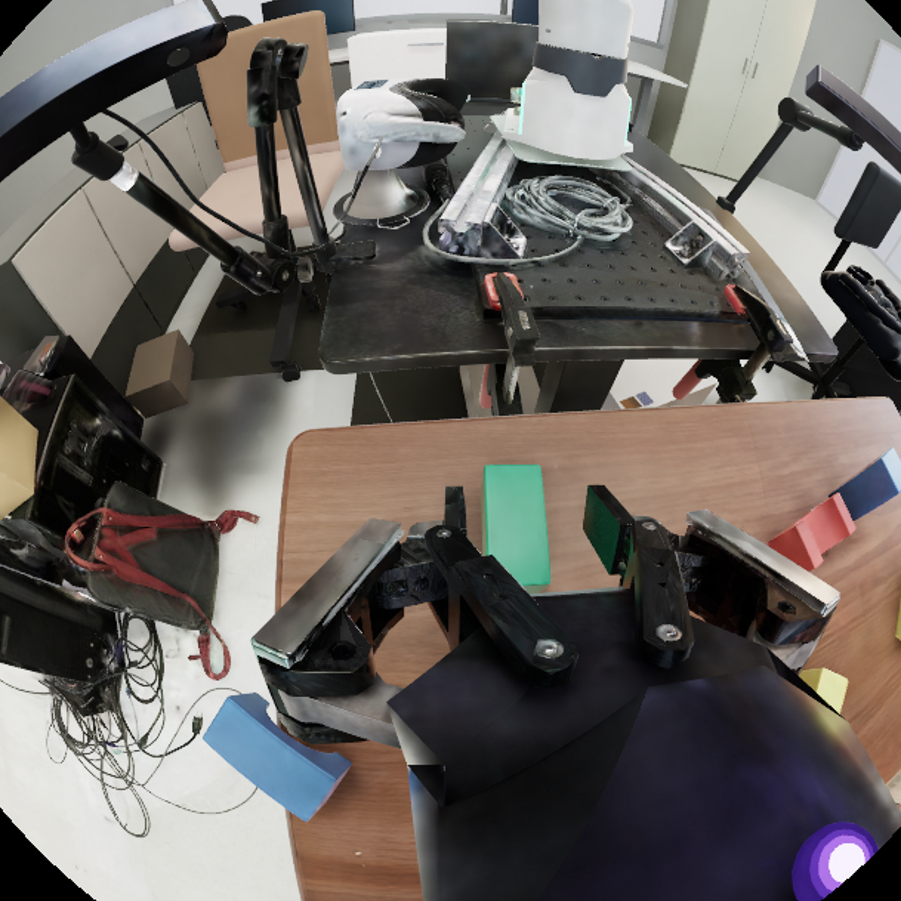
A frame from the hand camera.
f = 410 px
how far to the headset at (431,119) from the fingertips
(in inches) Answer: 13.8
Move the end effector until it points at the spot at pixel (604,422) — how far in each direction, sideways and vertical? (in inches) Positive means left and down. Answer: -2.6, -0.6
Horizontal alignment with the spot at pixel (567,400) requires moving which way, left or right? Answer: right
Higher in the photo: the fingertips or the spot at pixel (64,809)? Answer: the fingertips
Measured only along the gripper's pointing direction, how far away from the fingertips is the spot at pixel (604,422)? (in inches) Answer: 3.3
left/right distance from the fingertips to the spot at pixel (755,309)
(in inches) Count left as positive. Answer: -10.8
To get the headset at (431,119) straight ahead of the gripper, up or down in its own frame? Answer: up
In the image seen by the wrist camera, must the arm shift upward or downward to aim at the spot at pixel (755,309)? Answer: up
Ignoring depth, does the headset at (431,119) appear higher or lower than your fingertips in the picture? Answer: higher
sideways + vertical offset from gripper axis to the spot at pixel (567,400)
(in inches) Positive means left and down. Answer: -5.0, 1.0
